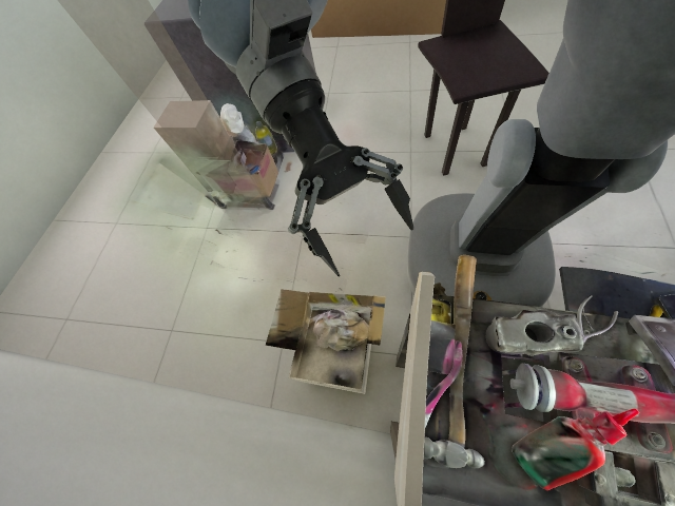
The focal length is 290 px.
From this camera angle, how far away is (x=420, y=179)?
5.535 ft

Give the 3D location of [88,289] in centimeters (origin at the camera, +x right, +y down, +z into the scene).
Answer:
(-139.5, 20.4, 160.6)

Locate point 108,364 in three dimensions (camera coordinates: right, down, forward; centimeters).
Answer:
(-112.1, 54.4, 140.4)

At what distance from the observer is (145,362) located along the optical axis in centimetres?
138.9

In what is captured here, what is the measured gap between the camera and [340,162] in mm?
312

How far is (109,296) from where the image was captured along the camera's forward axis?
1571 mm

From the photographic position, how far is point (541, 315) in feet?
1.351

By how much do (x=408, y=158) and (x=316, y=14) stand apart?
1456mm

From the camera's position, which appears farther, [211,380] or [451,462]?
[211,380]

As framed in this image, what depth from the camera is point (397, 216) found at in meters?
1.593

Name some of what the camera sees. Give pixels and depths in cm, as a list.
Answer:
- carton (338, 351): 115.4 cm
- grey metal block (538, 329): 43.2 cm
- wooden chair (456, 55): 126.6 cm
- bench grinder (528, 382): 36.2 cm
- ball peen hammer (450, 455): 38.5 cm
- cardboard box (253, 154): 156.9 cm

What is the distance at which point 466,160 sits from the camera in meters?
1.709

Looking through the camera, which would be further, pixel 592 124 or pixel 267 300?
pixel 267 300

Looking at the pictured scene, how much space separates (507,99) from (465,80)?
274mm

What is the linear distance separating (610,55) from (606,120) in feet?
0.336

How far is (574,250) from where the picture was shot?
138.8 cm

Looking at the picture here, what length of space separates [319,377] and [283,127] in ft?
3.362

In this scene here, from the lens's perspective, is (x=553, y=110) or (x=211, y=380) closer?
(x=553, y=110)
